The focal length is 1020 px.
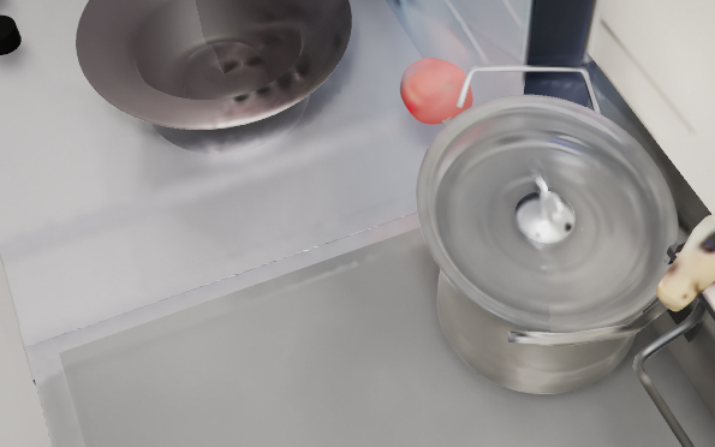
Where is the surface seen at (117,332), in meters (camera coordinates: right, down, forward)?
(-0.216, 0.098, 0.918)

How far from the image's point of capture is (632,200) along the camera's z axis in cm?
82.2

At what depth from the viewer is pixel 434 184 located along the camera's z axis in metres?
0.80

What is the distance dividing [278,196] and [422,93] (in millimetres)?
197

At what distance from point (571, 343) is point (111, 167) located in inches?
20.40

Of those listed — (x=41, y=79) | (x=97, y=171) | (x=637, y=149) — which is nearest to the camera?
(x=637, y=149)

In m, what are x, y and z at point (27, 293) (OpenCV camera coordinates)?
(-0.306, 0.065, 0.946)

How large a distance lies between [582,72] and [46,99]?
0.57 metres

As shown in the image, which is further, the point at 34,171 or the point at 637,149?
the point at 34,171

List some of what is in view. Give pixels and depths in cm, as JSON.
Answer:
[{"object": "round lidded cookware", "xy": [492, 206], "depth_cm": 81.5}]

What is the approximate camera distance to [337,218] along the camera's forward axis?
3.224 ft

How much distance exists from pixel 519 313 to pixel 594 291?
69 millimetres

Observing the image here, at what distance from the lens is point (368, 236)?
3.185 feet

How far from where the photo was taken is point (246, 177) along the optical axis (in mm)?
1015

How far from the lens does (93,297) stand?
941 mm

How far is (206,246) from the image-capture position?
970 mm

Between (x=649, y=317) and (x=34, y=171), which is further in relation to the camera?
(x=34, y=171)

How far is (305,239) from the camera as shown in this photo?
96.7 centimetres
